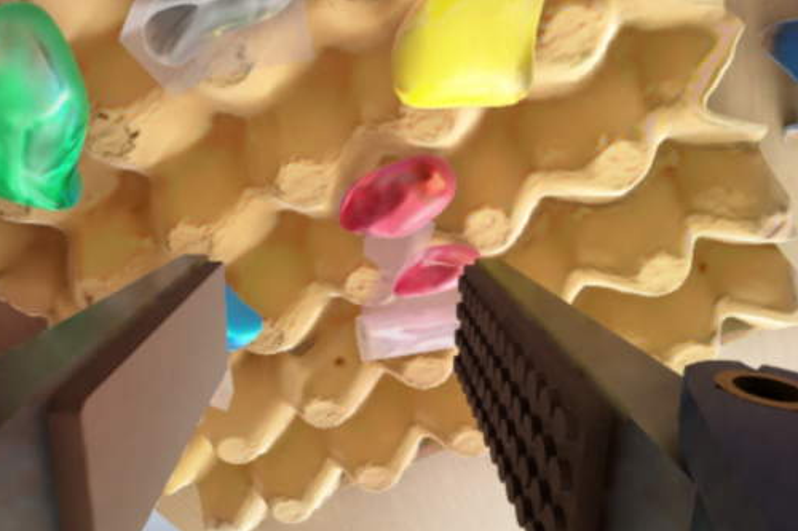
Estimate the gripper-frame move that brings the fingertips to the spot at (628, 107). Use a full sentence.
The arm brings its fingertips to the spot at (628, 107) by translating the gripper 10.0 cm right, 4.0 cm up and 11.7 cm forward.
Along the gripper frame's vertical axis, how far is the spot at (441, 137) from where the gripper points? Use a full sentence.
In the wrist view, the vertical jog that puts the tool tip in line with the spot at (441, 137) is 3.0 cm up.
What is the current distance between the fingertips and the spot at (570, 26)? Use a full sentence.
The spot at (570, 26) lies roughly 13.5 cm from the fingertips.
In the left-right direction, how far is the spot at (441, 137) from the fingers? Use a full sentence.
Measured left/right from the fingertips, the spot at (441, 137) sits 3.2 cm right.
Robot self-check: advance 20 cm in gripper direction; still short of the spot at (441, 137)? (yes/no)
no
